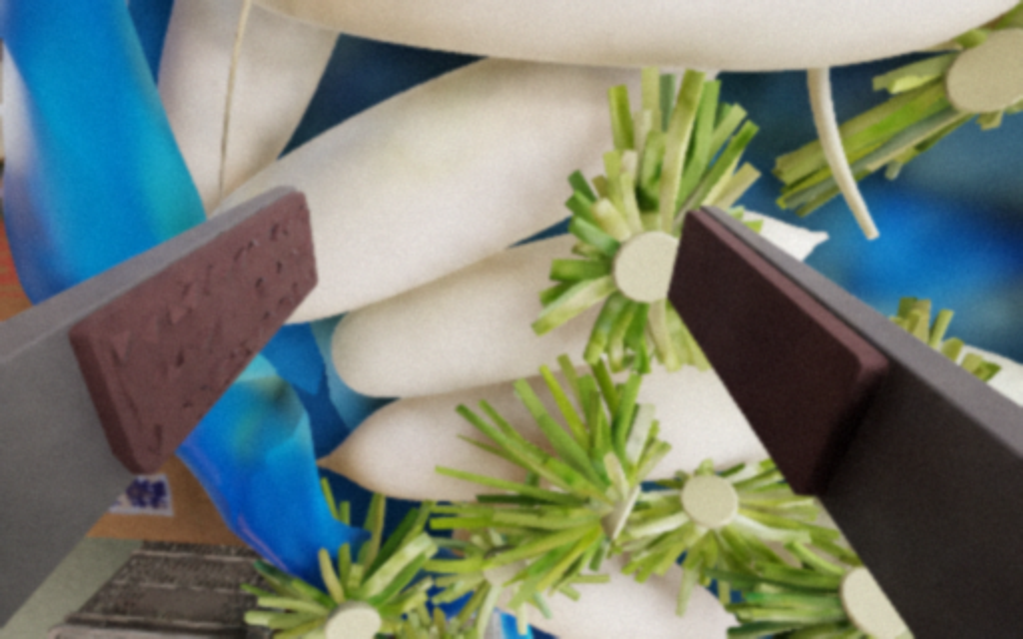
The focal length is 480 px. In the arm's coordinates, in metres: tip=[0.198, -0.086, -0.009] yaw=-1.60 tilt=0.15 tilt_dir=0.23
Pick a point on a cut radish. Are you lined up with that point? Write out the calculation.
Cut radish: at (642, 182)
Where the gripper would land: (510, 203)
Offset right in the picture ≈ 0.038 m
Offset up in the picture ≈ 0.011 m
Picture right, in the arm's axes = (cos(yaw), sin(yaw)) = (cos(-1.60), sin(-1.60)) = (-0.029, -1.000)
Picture up, in the arm's axes = (-sin(yaw), cos(yaw)) = (1.000, -0.029)
Move = offset right * picture right + offset up * picture up = 0.038 * (-0.029, -1.000) + 0.011 * (1.000, -0.029) = (0.010, -0.038) m
Target = tip + move = (0.198, -0.086) + (0.010, -0.038) = (0.208, -0.124) m
Length of the move = sqrt(0.010^2 + (-0.038)^2) = 0.039 m
Lined up (within 0.02 m)? 0.039 >= 0.02, so no
